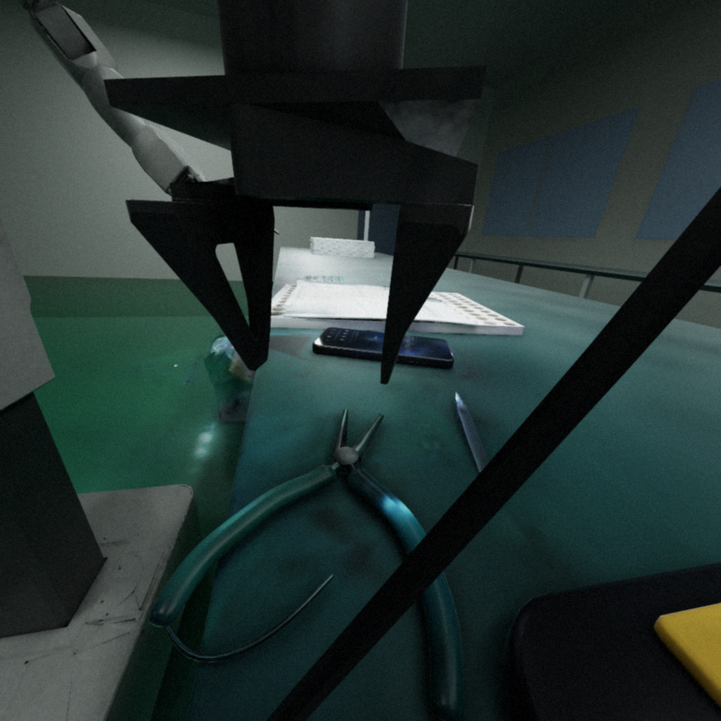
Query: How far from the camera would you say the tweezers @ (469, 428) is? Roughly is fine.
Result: 22 cm
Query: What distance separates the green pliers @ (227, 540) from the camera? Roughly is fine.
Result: 12 cm
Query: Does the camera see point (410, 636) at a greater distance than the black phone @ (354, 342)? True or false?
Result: false
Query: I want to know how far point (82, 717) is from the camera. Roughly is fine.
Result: 42 cm
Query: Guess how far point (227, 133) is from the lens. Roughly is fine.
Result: 11 cm
